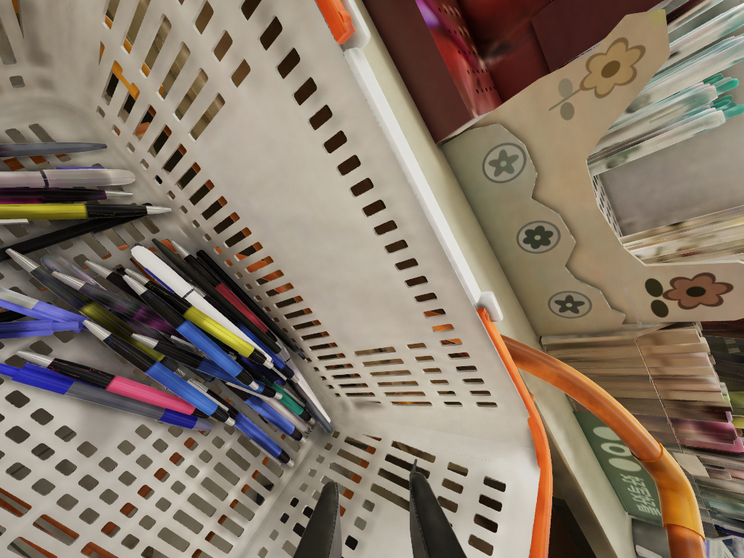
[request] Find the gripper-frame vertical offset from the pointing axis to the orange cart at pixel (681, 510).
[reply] down by 18.7 cm
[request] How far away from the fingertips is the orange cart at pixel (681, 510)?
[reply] 34.7 cm
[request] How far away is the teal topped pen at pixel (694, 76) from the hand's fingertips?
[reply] 32.4 cm
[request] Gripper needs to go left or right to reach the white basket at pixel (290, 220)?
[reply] left
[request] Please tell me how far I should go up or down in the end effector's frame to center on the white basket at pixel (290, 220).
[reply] up by 5.8 cm
